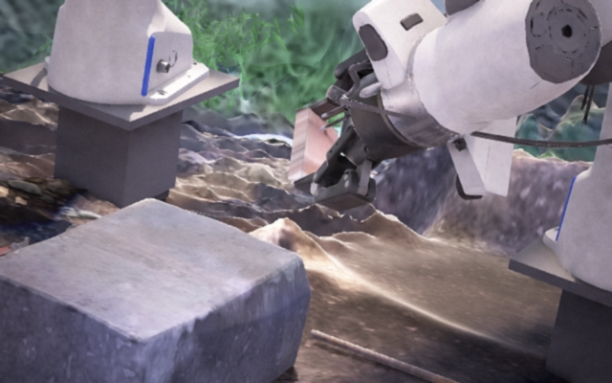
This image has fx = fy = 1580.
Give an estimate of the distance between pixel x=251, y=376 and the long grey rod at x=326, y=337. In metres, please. 0.18
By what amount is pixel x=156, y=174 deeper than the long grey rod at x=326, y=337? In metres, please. 0.39
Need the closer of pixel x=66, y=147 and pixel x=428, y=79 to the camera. pixel x=428, y=79
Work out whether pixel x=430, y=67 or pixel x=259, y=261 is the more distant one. pixel x=259, y=261
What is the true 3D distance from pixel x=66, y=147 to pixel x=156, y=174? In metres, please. 0.12
